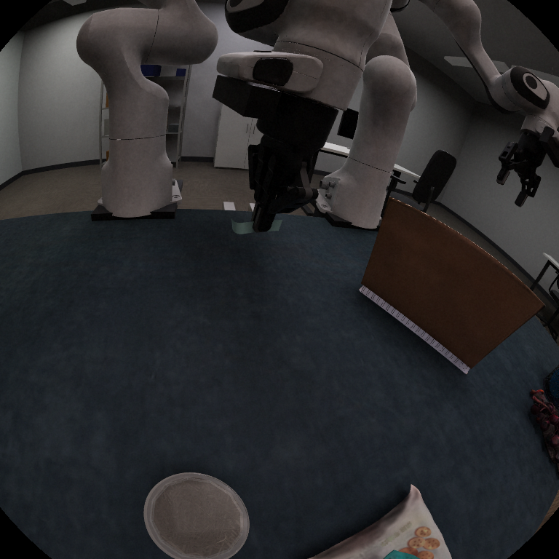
distance from camera to the spot at pixel (287, 42), in centimeters? Around 14.1 centimetres.
Where along the depth axis is the spot at pixel (338, 74), counting from the camera, in centimeters? Around 15.3 centimetres.
What's the depth to the spot at pixel (162, 131), in centimeters? Around 34.9 centimetres.
Can you tell me whether the spot at pixel (426, 220) or the spot at pixel (392, 145) is closer to the camera? The spot at pixel (426, 220).
In this picture, how far from the camera is the spot at pixel (410, 257), in centimeters? Around 26.5 centimetres.
Please determine how far apart the spot at pixel (162, 131) and the spot at pixel (287, 42) are. Measure in centimeters. Around 30.3 centimetres.
distance camera the spot at pixel (522, 197)
Measure in centimeters. Around 35.7 centimetres.
